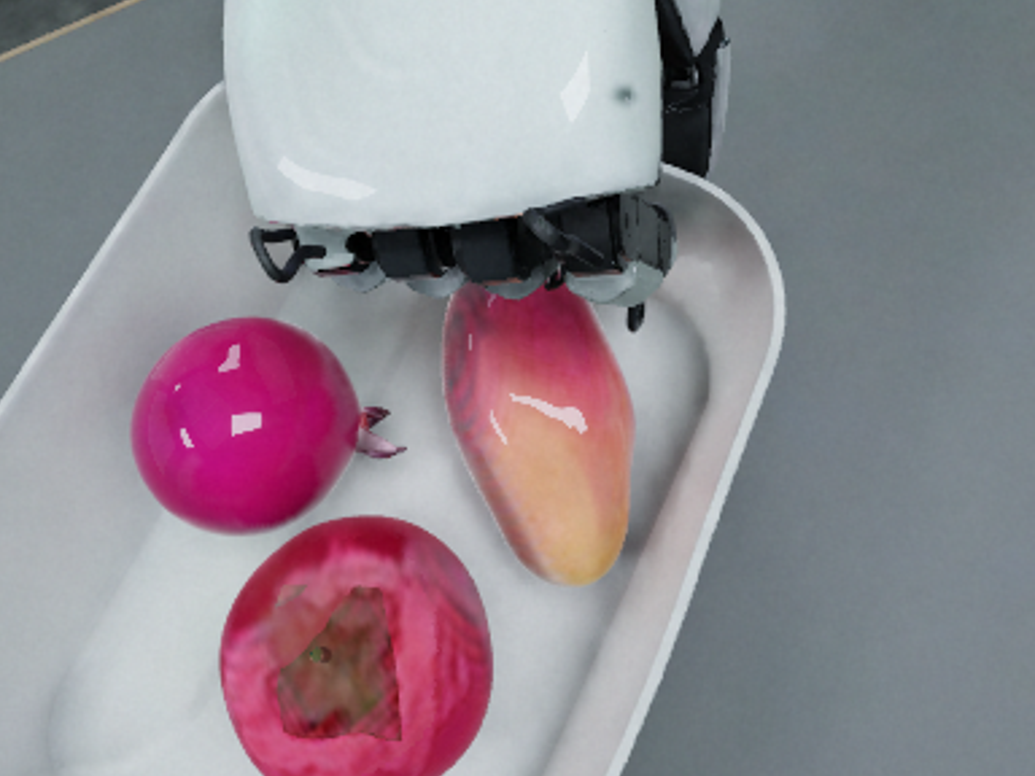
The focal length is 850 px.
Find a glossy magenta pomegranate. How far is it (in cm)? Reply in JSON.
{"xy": [208, 435], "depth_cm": 26.8}
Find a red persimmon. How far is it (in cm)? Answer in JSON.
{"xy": [389, 664], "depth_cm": 24.8}
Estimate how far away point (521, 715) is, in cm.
29.5
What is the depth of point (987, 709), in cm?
27.3
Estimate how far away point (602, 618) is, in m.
0.300
